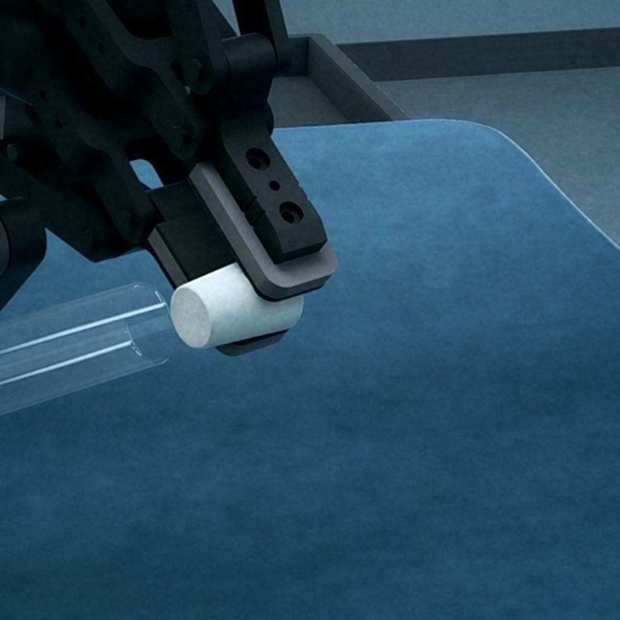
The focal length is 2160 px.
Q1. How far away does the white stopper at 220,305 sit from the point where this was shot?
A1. 50.4 centimetres

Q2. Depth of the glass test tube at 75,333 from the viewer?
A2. 47.5 centimetres

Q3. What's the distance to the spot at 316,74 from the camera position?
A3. 165.4 centimetres

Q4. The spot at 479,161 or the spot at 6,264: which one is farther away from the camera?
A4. the spot at 479,161

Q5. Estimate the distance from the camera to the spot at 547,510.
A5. 73.4 centimetres

